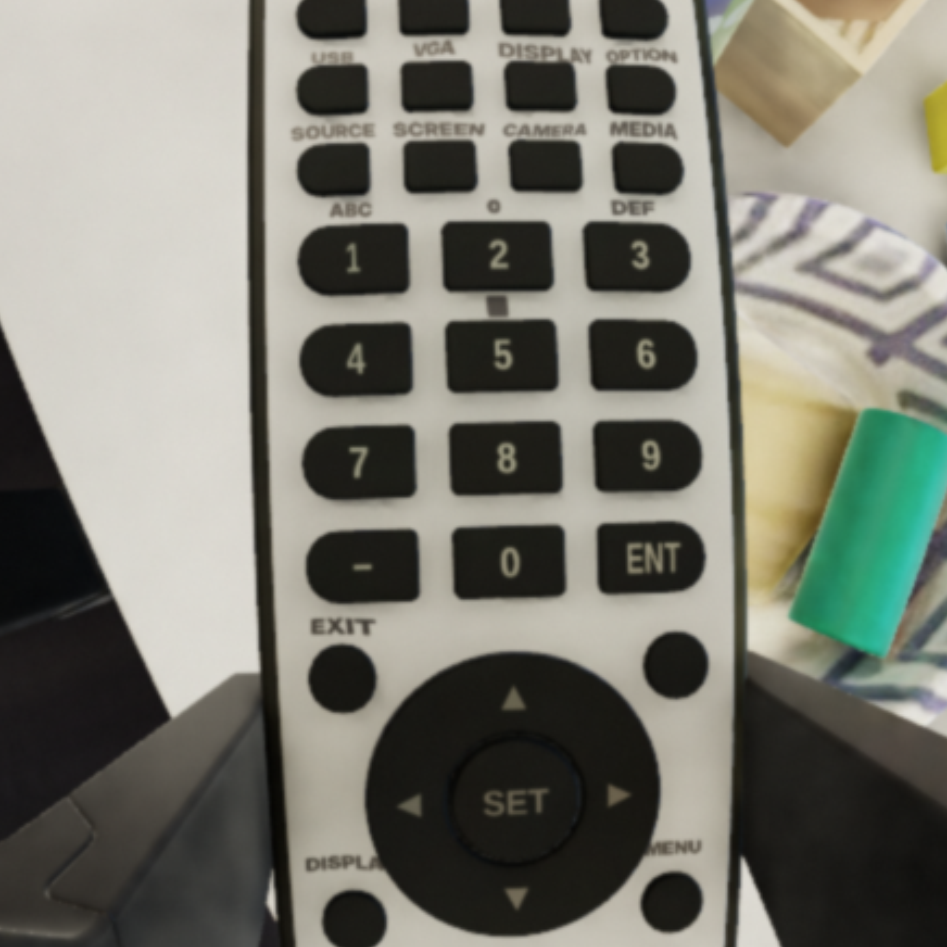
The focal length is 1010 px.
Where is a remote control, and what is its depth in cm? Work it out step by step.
Location: (587, 930)
Opposite edges: (258, 630), (746, 615)
Size in the image = √((746 - 258)² + (630 - 615)²) = 488 px
Real size ≈ 4.8 cm
Depth = focal length × real size / size in the image = 1010 × 4.8 / 488 = 9.9 cm
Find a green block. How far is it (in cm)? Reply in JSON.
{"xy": [885, 526], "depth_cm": 23.6}
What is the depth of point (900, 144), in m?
0.260
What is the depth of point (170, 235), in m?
0.272
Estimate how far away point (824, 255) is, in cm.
23.6
